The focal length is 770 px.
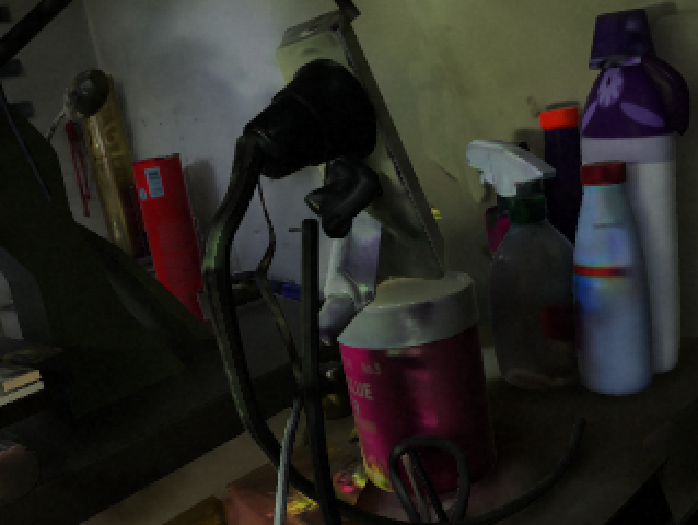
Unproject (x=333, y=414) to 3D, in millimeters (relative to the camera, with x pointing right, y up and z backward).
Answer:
(-14, -133, -676)

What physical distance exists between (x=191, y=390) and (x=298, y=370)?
5.38 inches

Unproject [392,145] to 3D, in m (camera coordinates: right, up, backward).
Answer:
(0.017, 0.047, -0.312)

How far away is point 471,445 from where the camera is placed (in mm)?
513

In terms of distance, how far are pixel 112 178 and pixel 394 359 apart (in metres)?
0.830

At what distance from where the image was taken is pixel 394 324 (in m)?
0.487

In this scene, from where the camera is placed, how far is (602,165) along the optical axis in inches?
23.14

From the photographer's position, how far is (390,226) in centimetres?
33.7

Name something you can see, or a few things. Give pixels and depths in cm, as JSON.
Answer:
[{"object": "clear spray bottle", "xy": [524, 337], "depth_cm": 63.7}]

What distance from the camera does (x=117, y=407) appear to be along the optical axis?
0.688m

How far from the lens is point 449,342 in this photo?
1.627 feet

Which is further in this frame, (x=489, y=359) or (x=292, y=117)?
(x=489, y=359)

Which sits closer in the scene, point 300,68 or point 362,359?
point 300,68

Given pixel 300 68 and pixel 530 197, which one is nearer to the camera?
pixel 300 68

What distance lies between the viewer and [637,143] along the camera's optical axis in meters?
0.599

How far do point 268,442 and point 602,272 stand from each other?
0.360 m

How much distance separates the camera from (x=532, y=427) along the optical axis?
587 mm

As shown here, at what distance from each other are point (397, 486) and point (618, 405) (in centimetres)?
20.9
